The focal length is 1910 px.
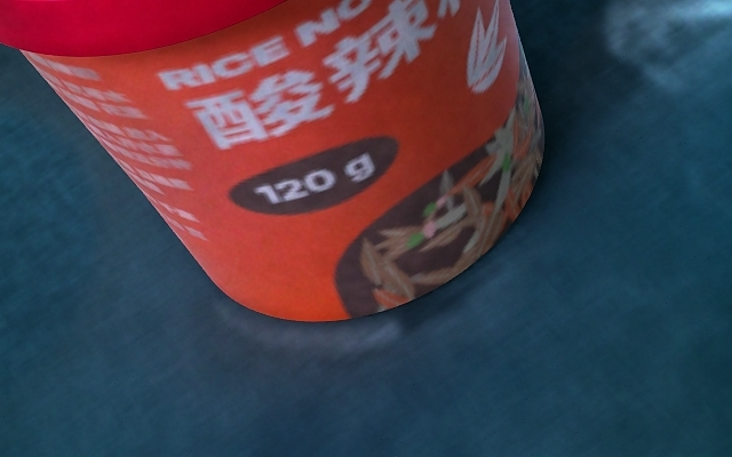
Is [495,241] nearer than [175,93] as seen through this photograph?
No

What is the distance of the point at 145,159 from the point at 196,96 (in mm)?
32

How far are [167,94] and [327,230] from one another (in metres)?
0.055

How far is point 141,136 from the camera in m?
0.383

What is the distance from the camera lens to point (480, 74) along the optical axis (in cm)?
40.0

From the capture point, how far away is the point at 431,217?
41.1 centimetres

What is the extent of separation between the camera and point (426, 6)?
1.224ft

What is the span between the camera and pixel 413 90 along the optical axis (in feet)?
1.257

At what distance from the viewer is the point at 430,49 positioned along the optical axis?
38.0cm

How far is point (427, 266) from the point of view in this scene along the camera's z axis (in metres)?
0.421

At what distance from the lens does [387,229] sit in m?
0.407

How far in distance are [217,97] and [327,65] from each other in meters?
0.022

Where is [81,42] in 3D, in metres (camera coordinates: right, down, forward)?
(-0.052, -0.034, 0.349)

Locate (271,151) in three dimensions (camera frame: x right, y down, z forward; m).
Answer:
(-0.019, -0.015, 0.380)

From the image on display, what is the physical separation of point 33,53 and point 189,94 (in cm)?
3.4

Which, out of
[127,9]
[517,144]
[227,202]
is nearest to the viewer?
[127,9]

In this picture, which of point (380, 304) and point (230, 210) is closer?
point (230, 210)

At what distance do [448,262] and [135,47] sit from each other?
4.15 inches

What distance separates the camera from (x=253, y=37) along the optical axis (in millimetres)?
353

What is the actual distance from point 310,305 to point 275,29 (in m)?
0.092

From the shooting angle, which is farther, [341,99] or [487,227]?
[487,227]

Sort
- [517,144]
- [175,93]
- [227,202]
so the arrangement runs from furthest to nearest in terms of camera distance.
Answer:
[517,144] → [227,202] → [175,93]

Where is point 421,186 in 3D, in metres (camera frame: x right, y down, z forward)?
(0.012, -0.009, 0.403)
